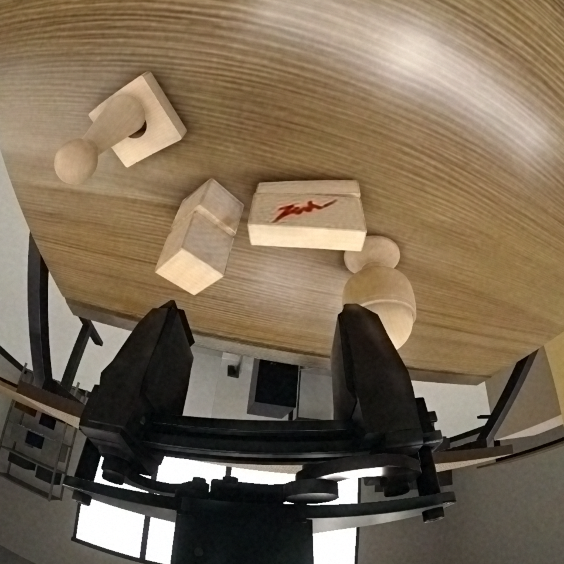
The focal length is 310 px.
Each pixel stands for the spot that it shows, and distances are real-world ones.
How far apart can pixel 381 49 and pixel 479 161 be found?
89 mm

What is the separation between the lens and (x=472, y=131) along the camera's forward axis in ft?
0.453

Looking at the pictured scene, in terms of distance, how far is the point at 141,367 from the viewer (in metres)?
0.077

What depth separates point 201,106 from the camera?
0.481 feet

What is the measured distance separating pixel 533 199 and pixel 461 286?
0.340ft

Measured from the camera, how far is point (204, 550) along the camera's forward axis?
0.145 feet

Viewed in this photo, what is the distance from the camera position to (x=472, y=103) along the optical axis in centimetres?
12.6

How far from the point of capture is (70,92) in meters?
0.133

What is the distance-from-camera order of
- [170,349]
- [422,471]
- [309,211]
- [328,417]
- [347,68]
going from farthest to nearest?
[328,417] > [309,211] > [347,68] > [170,349] > [422,471]

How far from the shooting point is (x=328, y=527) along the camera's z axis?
0.062 m

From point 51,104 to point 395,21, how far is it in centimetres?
20.1

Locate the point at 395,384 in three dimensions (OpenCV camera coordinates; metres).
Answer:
(0.029, 0.026, 0.072)

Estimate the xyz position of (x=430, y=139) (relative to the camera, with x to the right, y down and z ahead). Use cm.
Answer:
(8.2, -8.0, 14.8)

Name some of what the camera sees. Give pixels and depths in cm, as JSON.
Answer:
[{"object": "wooden egg cup", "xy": [380, 272], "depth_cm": 18.6}, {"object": "square block", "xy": [163, 117], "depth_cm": 14.2}, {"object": "wooden block", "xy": [307, 223], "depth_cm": 15.6}]

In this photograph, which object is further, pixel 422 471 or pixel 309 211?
pixel 309 211

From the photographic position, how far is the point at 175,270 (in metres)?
0.165

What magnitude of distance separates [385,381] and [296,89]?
13.9 centimetres

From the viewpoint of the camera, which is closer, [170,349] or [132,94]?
[170,349]
